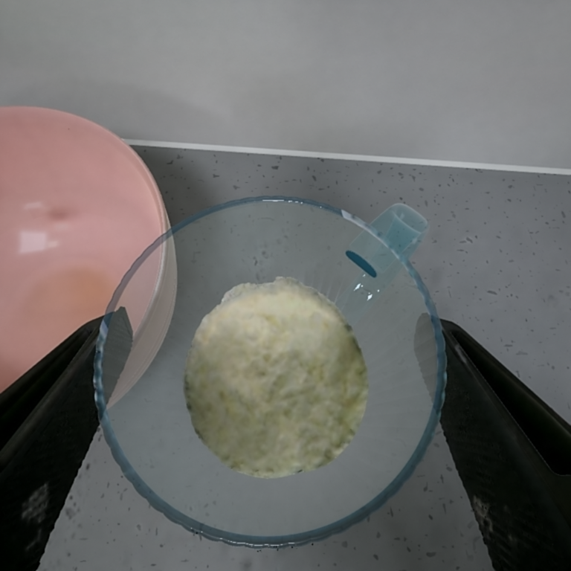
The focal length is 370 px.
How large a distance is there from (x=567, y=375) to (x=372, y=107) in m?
0.172

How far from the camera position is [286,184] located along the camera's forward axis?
0.233 metres

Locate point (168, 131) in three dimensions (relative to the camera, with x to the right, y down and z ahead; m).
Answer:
(-0.073, -0.096, 0.234)

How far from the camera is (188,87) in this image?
20.1cm

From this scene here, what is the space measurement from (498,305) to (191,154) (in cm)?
20.5

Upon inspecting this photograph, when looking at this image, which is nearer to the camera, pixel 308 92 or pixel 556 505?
pixel 556 505

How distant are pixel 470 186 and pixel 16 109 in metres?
0.242

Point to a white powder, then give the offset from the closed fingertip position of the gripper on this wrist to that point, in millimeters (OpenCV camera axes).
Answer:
(254,348), offset (-8, 11, 34)

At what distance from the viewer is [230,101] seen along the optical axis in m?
0.208

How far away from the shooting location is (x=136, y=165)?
0.505 feet

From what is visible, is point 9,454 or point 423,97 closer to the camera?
point 9,454

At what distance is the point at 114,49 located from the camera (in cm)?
18.4

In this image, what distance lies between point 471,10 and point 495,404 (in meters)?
0.161

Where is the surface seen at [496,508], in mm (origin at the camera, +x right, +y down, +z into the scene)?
(38, 40, 67)

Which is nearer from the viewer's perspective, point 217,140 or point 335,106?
point 335,106

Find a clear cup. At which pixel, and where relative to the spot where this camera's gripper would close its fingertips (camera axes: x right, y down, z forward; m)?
(242, 239), offset (-0.010, -0.027, 0.009)

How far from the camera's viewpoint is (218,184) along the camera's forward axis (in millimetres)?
234

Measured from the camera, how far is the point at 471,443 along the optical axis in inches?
3.00

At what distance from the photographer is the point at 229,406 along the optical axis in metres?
0.137
